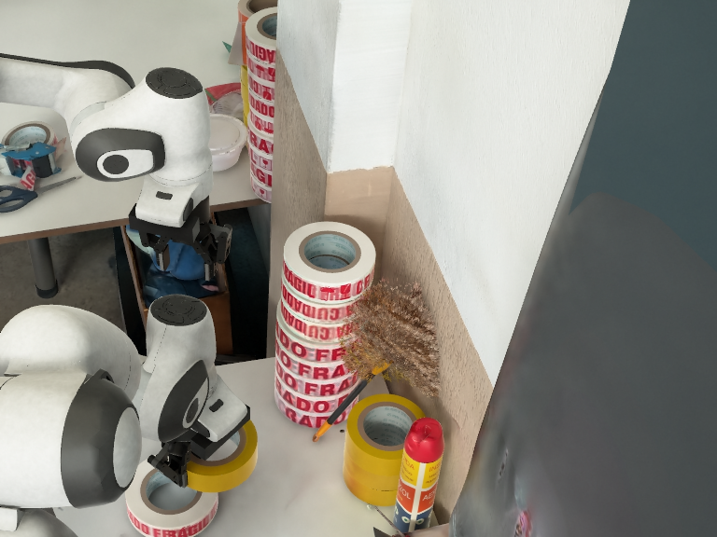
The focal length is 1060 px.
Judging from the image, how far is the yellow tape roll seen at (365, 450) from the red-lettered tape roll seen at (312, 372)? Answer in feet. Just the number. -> 0.5
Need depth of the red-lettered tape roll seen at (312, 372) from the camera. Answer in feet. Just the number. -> 5.5
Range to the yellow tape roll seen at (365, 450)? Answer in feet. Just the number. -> 5.3
